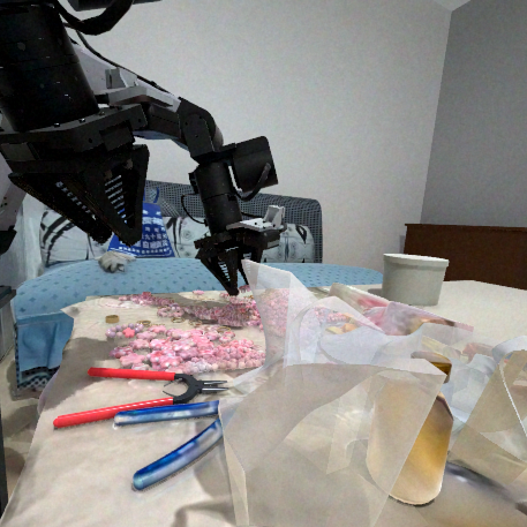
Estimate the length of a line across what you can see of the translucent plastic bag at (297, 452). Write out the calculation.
Physical size ~ 9.8 cm
Edge pixels: (226, 456), (412, 446)
Size in the image = sqrt((412 - 226)**2 + (456 - 446)**2) = 186 px
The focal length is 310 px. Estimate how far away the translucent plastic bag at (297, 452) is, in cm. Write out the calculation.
Depth = focal length * physical size / size in the image = 310 * 9.8 / 186 = 16.3 cm
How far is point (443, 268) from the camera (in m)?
0.752
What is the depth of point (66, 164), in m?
0.189
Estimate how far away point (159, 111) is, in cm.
25.7
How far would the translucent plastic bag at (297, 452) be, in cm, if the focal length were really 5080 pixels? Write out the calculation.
Depth = focal length * physical size / size in the image = 5080 * 9.8 / 186 = 267.7 cm
